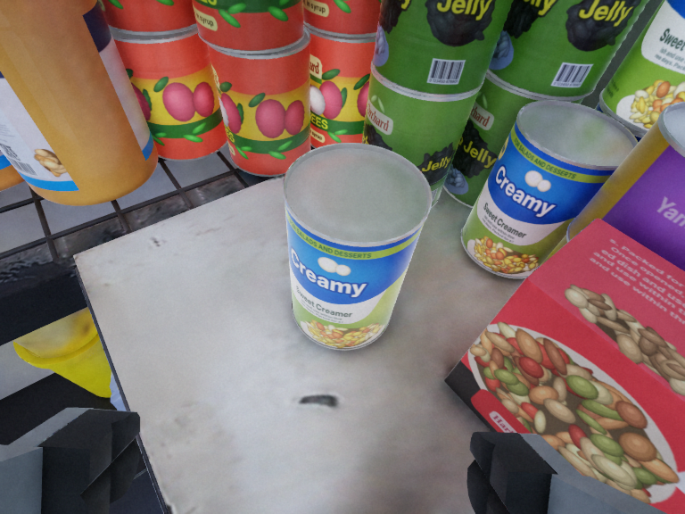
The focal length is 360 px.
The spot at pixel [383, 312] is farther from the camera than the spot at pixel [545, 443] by 143 millimeters.
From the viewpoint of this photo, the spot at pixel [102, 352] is 732 millimeters away.
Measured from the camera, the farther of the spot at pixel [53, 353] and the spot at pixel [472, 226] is the spot at pixel [53, 353].
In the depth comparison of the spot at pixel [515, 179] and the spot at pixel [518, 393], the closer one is the spot at pixel [518, 393].
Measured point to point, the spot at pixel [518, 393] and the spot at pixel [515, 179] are 135 millimeters apart.
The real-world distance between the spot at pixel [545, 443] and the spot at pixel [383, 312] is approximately 144 millimeters.
